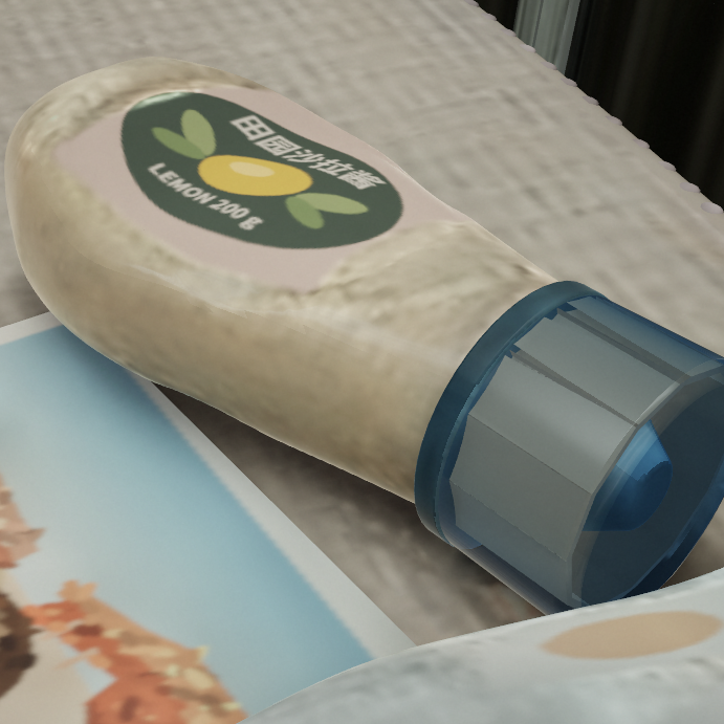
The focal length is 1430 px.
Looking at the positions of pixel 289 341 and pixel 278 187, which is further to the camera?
pixel 278 187

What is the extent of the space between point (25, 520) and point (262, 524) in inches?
1.64

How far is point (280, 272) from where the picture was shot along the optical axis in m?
0.253

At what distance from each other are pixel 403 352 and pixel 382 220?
1.38 inches

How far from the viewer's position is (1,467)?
0.261 metres

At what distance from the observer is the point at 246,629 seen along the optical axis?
236 mm

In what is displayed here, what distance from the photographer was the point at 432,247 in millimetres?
254

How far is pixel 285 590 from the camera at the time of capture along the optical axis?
0.244m

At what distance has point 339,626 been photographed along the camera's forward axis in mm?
239

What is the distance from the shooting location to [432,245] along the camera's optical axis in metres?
0.255

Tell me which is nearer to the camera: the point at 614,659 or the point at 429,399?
the point at 614,659

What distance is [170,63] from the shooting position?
0.305 metres

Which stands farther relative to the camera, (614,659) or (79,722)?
(79,722)

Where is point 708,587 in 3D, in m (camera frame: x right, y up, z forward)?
(0.053, -0.034, 0.219)

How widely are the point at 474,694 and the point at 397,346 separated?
0.230 feet

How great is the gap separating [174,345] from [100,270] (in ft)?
0.065

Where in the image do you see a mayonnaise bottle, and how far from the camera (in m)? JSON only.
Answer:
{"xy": [236, 248], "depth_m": 0.257}

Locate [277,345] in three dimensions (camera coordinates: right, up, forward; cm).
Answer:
(-1.5, 0.3, 24.8)
